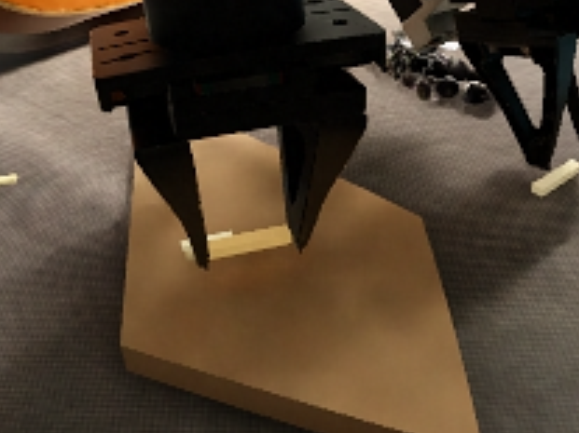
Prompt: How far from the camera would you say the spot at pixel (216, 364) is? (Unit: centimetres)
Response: Looking through the camera, the spot at pixel (216, 364) is about 25.0 cm away.

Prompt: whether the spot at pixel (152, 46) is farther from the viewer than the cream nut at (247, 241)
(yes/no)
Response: No.

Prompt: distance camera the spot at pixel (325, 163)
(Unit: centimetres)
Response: The camera sees the spot at pixel (325, 163) at a depth of 25.1 cm.

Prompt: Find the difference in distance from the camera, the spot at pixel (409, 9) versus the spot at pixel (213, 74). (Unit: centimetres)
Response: Depth-wise, the spot at pixel (409, 9) exceeds the spot at pixel (213, 74) by 17.6 cm.

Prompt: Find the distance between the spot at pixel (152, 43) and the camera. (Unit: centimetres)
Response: The distance between the lens and the spot at pixel (152, 43) is 23.0 cm.

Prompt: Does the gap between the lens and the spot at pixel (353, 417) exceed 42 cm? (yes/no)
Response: No.

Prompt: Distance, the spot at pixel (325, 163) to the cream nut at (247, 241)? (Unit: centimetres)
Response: The estimated distance from the cream nut at (247, 241) to the spot at pixel (325, 163) is 6.0 cm.

